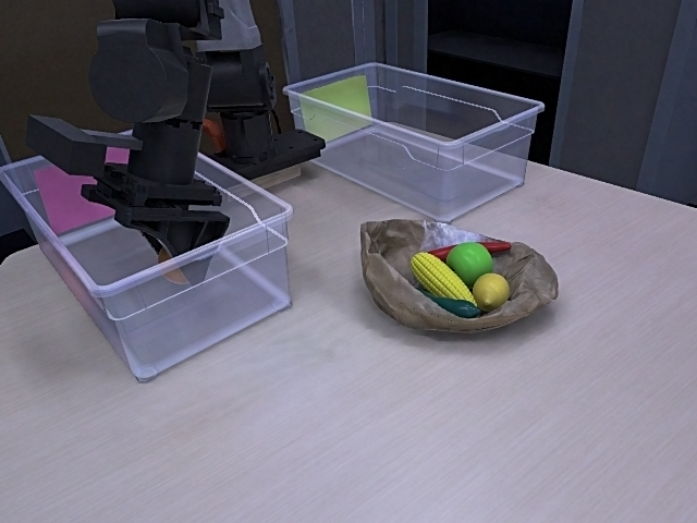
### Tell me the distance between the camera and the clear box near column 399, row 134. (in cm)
64.7 cm, roughly.

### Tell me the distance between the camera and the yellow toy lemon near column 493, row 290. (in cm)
50.4 cm, roughly.

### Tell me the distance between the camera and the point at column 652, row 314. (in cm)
51.5 cm, roughly.

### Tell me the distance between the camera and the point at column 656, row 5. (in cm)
163.0 cm, roughly.

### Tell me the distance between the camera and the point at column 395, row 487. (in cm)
38.2 cm, roughly.

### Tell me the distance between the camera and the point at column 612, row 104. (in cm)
184.0 cm, roughly.

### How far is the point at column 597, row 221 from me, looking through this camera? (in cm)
Estimated at 65.6 cm.

